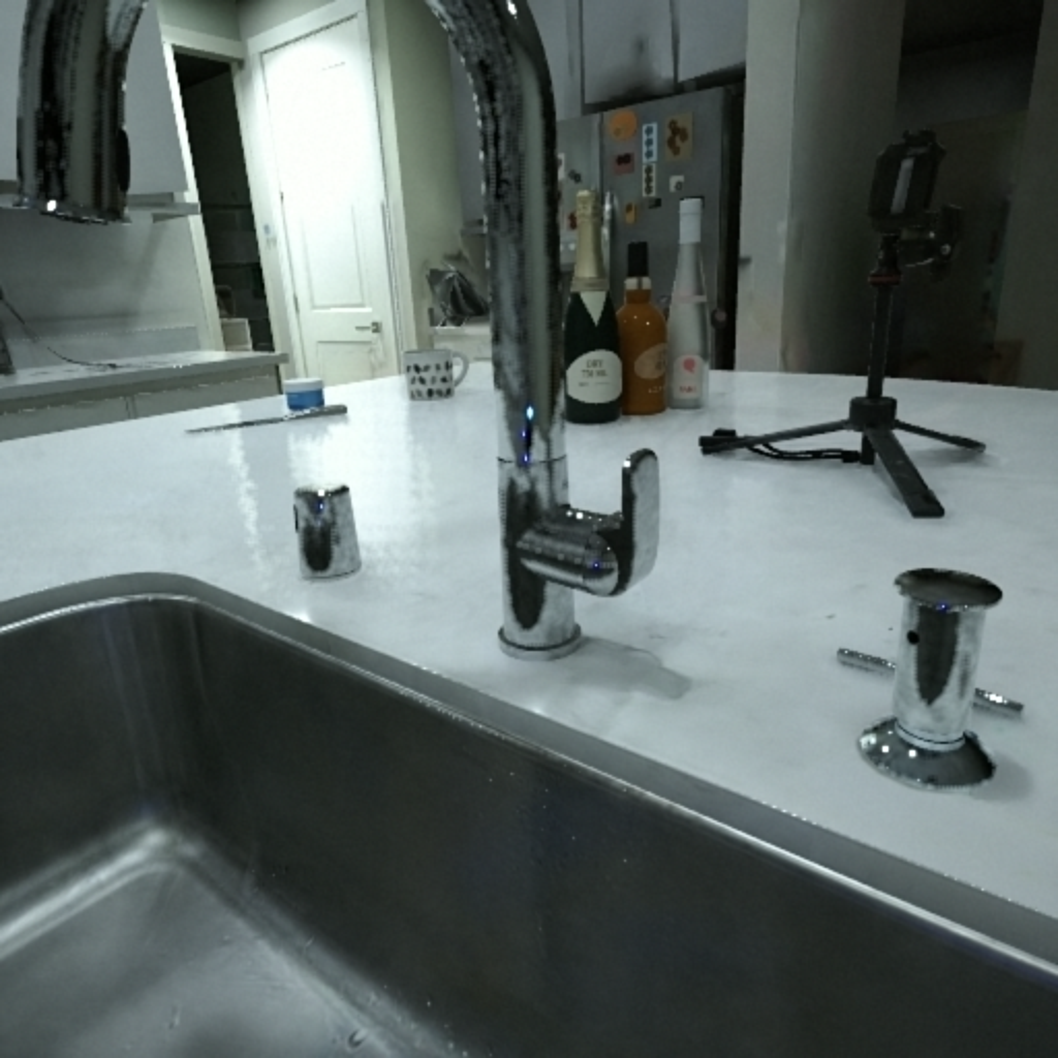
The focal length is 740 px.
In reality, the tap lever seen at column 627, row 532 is 1.1 inches wide.
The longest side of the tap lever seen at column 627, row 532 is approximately 3.1 inches.
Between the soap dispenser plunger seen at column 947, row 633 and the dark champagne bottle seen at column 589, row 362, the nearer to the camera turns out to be the soap dispenser plunger.
